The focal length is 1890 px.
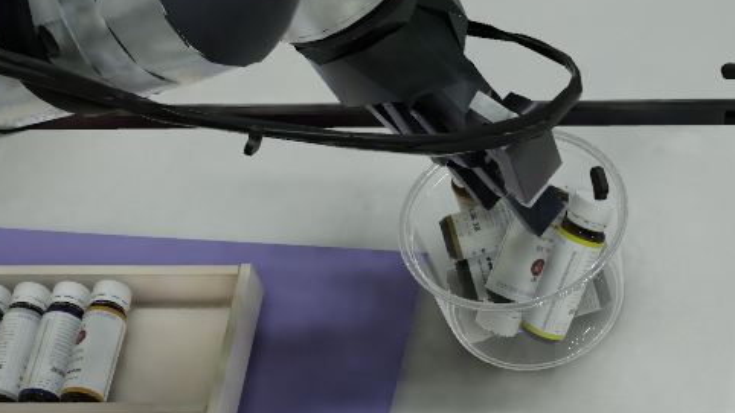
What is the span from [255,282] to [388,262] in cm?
7.4

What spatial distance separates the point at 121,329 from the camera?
1034 mm

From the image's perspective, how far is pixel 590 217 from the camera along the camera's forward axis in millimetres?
936

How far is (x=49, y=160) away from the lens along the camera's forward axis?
1.152 meters

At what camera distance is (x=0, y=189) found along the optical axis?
3.762 feet

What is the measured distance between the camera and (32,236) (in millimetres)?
1113

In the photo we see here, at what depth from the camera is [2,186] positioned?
3.766ft

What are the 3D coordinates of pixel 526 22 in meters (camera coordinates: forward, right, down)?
(1.132, 0.095, -0.110)

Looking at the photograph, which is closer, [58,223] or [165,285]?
[165,285]

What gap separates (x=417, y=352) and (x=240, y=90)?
23.5 centimetres

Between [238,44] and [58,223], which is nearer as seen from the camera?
[238,44]

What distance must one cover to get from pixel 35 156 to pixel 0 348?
16.5 cm

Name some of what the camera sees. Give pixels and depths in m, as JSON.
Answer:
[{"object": "bottle", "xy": [87, 377], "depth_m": 1.007}]

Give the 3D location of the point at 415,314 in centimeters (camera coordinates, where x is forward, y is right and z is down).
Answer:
(101.7, 2.6, 5.8)

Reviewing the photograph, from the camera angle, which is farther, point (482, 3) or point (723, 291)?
point (482, 3)

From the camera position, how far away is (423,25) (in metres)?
0.823

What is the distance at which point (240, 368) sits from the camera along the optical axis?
100.2 cm

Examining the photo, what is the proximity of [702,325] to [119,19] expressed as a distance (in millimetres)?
417
